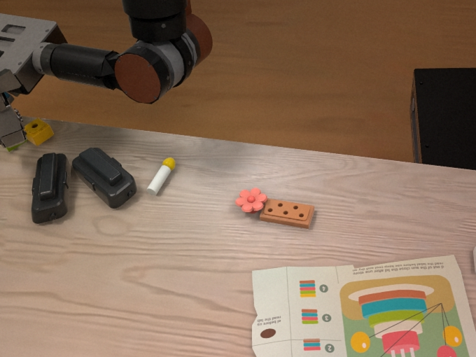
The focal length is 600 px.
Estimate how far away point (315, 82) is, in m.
2.12
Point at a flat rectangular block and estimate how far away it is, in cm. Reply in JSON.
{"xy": [292, 212], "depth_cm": 76.0}
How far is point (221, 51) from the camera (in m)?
2.30
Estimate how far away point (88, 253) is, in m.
0.77
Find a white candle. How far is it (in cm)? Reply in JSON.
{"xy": [163, 169], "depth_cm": 82.8}
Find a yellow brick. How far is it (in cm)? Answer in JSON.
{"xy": [37, 131], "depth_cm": 90.0}
